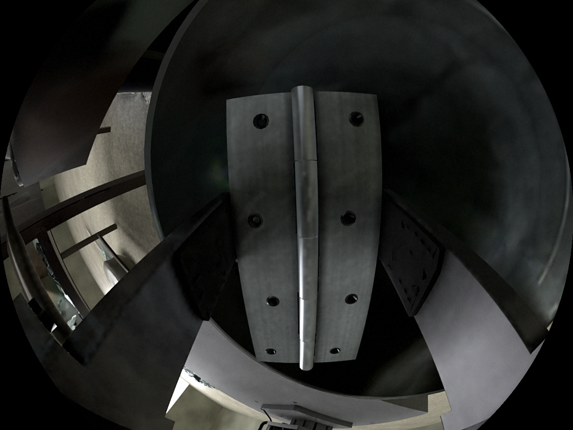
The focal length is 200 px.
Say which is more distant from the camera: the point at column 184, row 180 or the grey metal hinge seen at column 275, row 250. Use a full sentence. Ranking the point at column 184, row 180 and the grey metal hinge seen at column 275, row 250 by depth, the farther comes out as the point at column 184, row 180.
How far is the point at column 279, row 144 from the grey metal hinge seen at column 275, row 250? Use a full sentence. Going straight from the point at column 279, row 144 to the grey metal hinge seen at column 275, row 250 covers 3.9 centimeters.
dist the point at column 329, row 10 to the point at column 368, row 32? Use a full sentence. The point at column 368, row 32 lies at a distance from the point at column 329, row 10 of about 2.7 centimeters.
